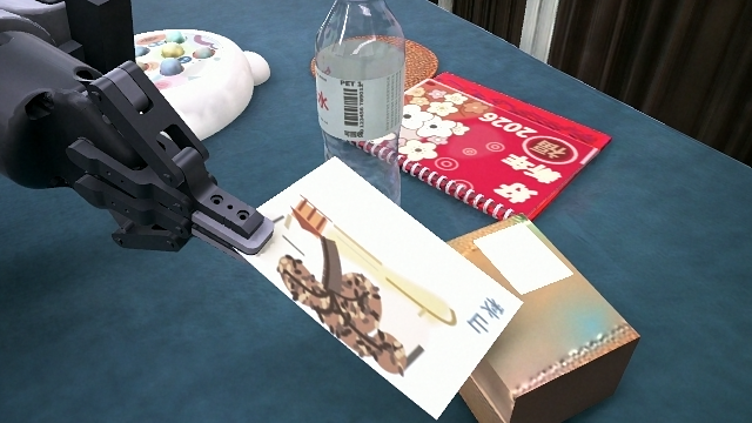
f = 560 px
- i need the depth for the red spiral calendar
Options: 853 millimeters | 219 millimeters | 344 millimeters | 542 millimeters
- 542 millimeters
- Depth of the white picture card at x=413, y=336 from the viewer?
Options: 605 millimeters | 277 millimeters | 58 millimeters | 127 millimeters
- 277 millimeters
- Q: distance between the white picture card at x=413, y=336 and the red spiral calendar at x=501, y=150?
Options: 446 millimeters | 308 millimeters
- 308 millimeters
